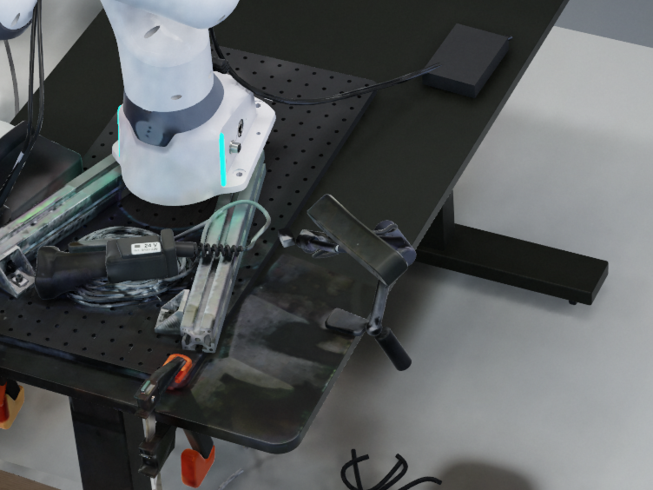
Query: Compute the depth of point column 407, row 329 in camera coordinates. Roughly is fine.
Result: Roughly 5.0 meters.
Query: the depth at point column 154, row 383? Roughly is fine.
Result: Looks like 3.7 meters.
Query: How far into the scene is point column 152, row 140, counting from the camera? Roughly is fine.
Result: Roughly 3.9 meters from the viewpoint.
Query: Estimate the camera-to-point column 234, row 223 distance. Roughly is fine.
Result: Roughly 3.9 meters from the viewpoint.
